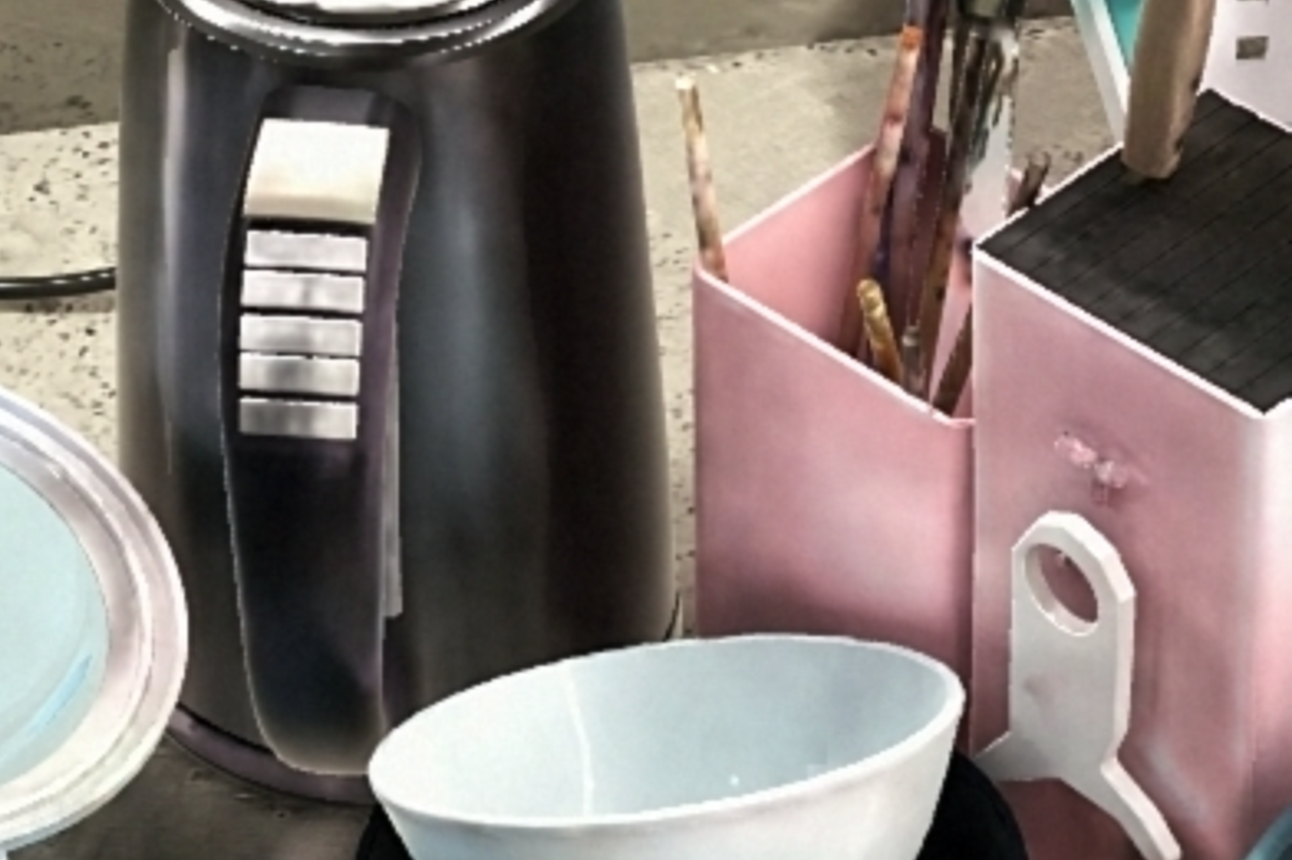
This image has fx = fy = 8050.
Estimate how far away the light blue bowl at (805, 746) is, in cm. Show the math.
Physical size ≈ 14.0 cm
Opposite edges: (375, 792), (938, 792)
Size in pixels = 938 - 375 = 563 px
Distance from the camera = focal length * physical size / size in pixels = 8050 * 14.0 / 563 = 200.2 cm
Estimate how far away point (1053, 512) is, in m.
2.016
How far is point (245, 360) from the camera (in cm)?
202.8
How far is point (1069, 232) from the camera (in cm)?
199.5
